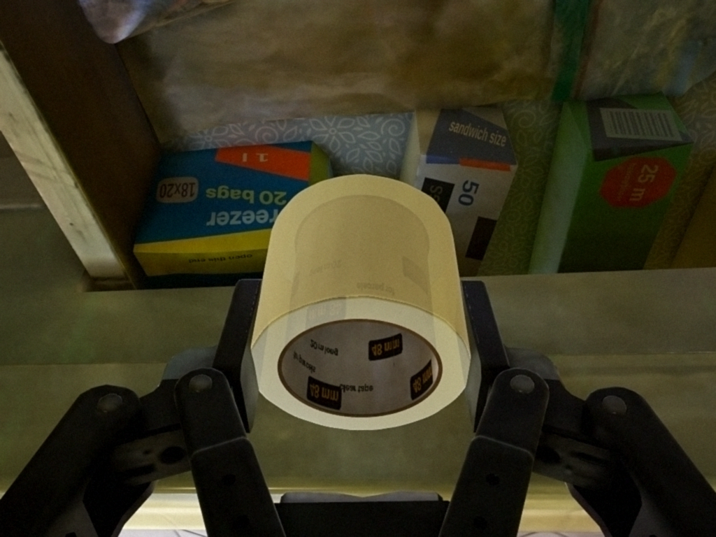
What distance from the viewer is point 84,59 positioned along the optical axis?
10.84 inches

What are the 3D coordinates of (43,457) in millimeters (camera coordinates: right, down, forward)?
(-60, 36, 115)

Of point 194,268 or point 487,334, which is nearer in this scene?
point 487,334

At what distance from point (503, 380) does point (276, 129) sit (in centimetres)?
24.4

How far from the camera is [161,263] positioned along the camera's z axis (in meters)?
0.313

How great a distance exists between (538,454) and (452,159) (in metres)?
0.185

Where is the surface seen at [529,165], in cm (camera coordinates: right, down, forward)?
(10.1, -6.1, 35.5)

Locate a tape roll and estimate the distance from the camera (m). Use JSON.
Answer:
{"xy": [338, 320], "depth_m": 0.142}

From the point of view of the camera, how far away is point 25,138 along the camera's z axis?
0.807 feet

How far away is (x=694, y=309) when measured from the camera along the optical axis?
25.9 centimetres

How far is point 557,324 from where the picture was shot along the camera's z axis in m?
0.261

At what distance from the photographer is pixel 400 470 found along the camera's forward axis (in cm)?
19.6

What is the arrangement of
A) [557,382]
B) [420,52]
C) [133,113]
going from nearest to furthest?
[557,382], [420,52], [133,113]

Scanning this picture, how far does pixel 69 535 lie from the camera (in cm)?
11.4

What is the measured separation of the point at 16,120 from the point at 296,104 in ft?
0.444

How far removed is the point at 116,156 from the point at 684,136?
27.6 centimetres

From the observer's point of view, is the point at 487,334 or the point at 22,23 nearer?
the point at 487,334

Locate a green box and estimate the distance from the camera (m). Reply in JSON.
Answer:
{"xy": [618, 138], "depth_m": 0.290}

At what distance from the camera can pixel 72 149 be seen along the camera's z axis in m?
0.261
